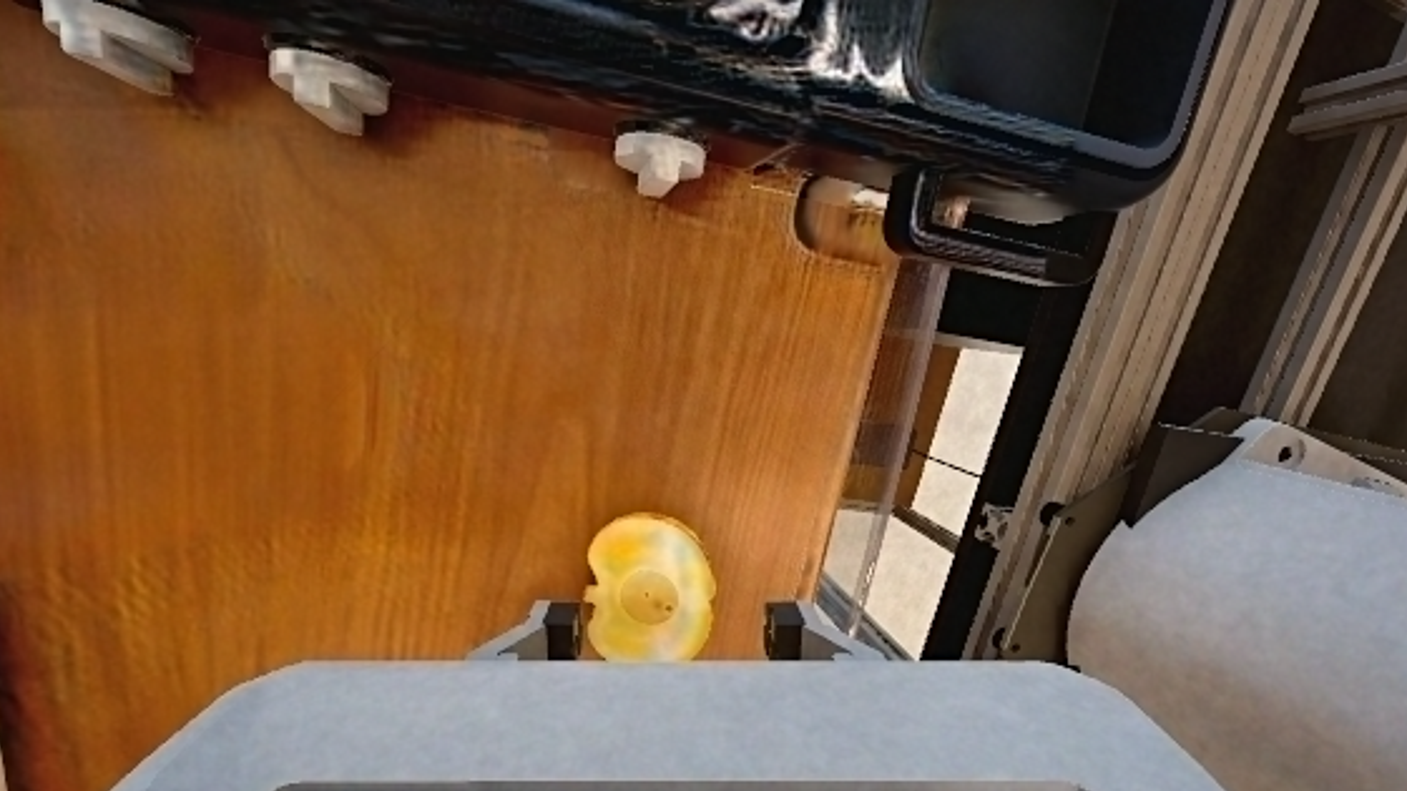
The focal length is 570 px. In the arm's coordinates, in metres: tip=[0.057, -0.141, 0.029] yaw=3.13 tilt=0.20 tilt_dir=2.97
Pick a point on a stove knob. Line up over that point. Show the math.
Stove knob: at (644, 151)
Where the gripper would land: (665, 598)
Gap right in the image ≈ -0.006 m
Gap up in the image ≈ 0.145 m
Image right, in the arm's axes = (cos(yaw), sin(yaw)) = (cos(3.13), sin(3.13)) = (-1.000, 0.012)
Image up, in the arm's axes = (-sin(yaw), cos(yaw)) = (-0.012, -1.000)
Move = gap right * image right + gap up * image up = -0.006 * (-1.000, 0.012) + 0.145 * (-0.012, -1.000) = (0.004, -0.145) m
Target = tip + move = (0.057, -0.141) + (0.004, -0.145) = (0.061, -0.286) m
Length of the move = sqrt(0.004^2 + (-0.145)^2) = 0.145 m
Lined up to begin with (within 0.02 m)? 0.145 >= 0.02, so no
